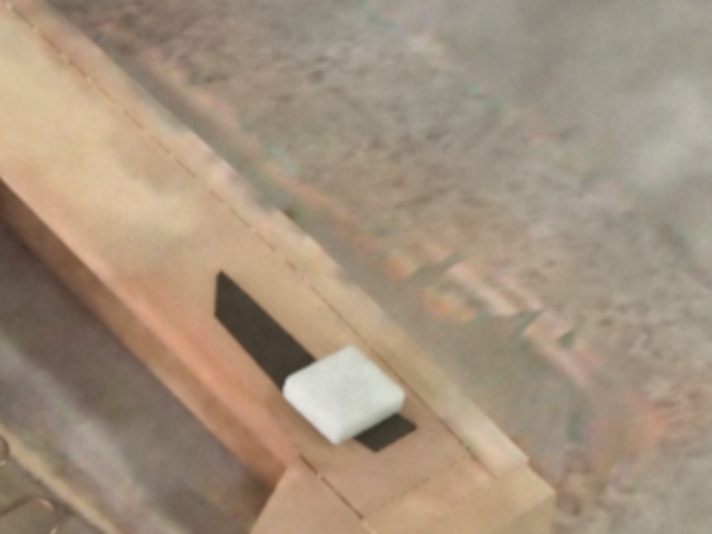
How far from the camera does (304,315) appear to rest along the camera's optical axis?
99.9cm

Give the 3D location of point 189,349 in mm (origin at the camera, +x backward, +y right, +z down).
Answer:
(-985, -90, 45)

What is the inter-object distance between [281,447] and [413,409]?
0.237ft

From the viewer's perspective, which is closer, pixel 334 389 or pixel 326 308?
pixel 334 389

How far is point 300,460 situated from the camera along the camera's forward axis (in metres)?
0.921

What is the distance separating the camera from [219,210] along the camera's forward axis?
3.479 feet

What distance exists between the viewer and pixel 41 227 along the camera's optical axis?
1274mm

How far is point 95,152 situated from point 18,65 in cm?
10.2

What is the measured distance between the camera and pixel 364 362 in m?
0.955

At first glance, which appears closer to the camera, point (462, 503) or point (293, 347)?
point (462, 503)

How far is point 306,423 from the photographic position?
939mm

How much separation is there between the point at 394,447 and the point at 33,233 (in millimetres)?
456

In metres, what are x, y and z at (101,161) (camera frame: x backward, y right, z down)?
(-1.090, -0.151, -0.063)

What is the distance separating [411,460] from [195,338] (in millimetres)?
143

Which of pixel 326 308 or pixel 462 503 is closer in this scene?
pixel 462 503

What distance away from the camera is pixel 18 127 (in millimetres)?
1111

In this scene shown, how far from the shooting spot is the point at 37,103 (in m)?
1.128
